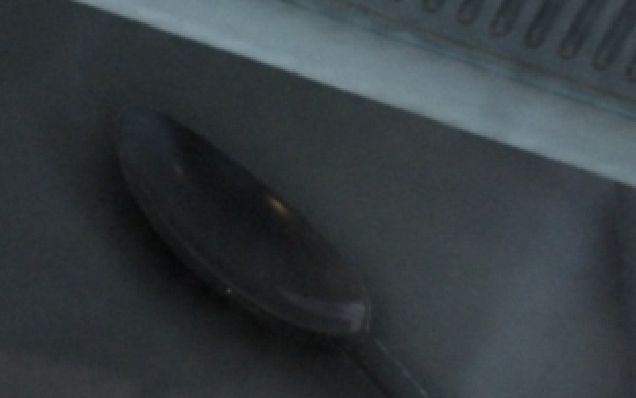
Q1. From the viewpoint of this shot, is the dark utensil at pixel (188, 178) under 500 mm away?
a) Yes
b) No
A1. b

Q2. Relative to the camera, is the spot at pixel (408, 41) nearer than the spot at pixel (459, 162)?
a) No
b) Yes
A2. b

Q3. What depth would a depth sensor at the camera report for the spot at pixel (276, 188)?
a) 556 mm
b) 962 mm
A3. b

Q4. Is the camera more than 400 mm away from the spot at pixel (60, 131)?
a) No
b) Yes
A4. b

Q5. Find the distance between the spot at pixel (29, 237) and the camera.
a) 1745 mm
b) 913 mm
A5. b

Q6. Give me the range from the camera to the spot at pixel (365, 45).
a) 1444 mm
b) 679 mm
A6. b

